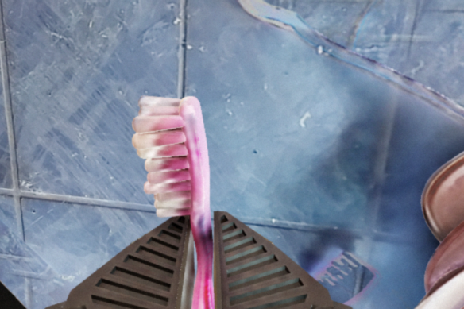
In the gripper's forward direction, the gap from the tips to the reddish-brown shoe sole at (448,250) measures 4.2 cm.
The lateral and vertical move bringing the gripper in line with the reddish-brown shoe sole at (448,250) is 11.9 cm right and 3.1 cm down.
